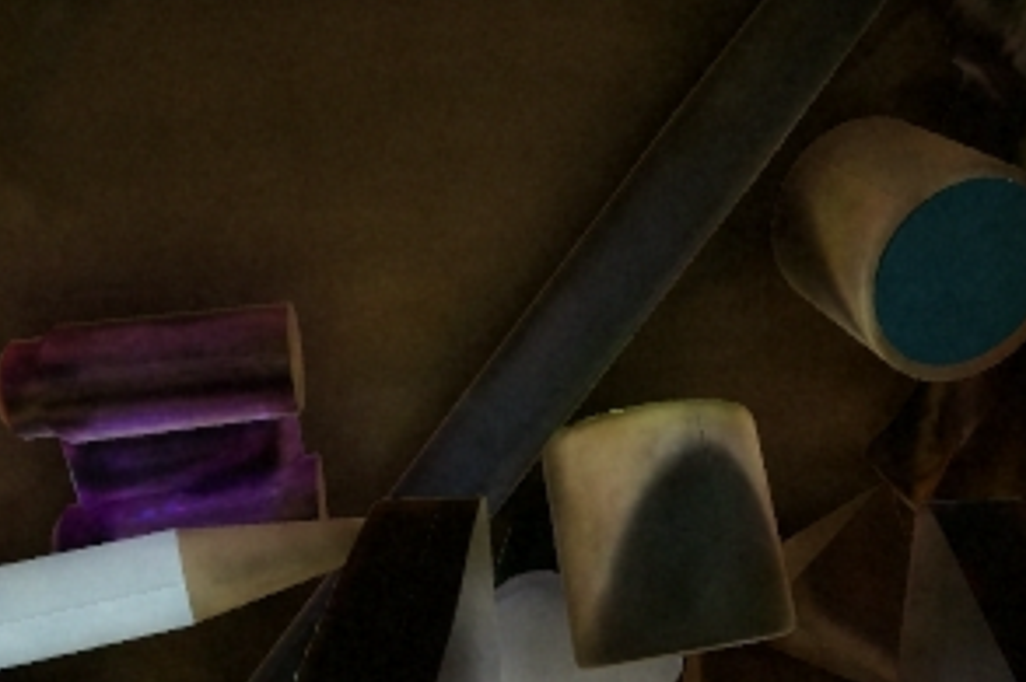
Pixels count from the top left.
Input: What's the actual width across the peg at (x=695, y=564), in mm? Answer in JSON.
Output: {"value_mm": 18}
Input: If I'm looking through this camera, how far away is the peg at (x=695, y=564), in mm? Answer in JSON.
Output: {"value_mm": 81}
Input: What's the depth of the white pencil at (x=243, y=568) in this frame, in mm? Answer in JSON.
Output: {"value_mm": 79}
